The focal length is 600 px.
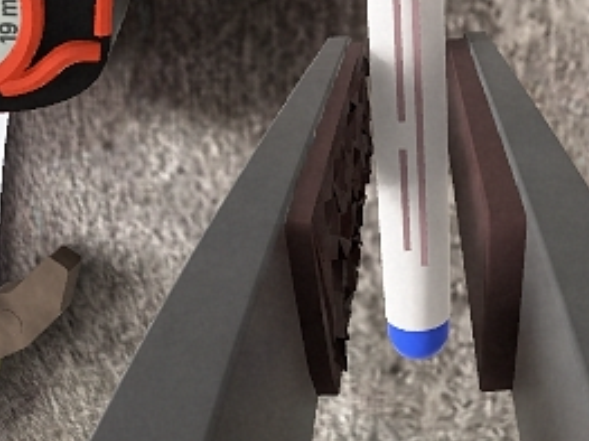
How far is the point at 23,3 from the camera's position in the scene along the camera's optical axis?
0.137 m

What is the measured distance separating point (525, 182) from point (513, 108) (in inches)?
0.64

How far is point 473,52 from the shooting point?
76mm

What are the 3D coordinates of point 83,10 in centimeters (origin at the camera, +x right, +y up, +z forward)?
(-5.7, 5.2, 14.3)

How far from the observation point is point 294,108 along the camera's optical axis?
0.211 ft

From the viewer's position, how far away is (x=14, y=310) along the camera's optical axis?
223 mm

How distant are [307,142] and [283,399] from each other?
25 millimetres

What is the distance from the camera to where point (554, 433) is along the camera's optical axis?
3.3 centimetres

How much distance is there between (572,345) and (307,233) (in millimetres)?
22

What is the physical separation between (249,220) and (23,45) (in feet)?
0.424

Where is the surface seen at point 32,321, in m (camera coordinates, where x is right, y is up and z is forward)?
(-0.106, -0.041, 0.223)

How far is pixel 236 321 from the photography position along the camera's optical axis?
0.035m

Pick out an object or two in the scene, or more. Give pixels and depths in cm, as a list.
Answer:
- blue handled pliers (19, 298): 22.0 cm

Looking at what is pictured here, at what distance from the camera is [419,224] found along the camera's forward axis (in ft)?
0.295

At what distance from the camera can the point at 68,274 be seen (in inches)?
8.29
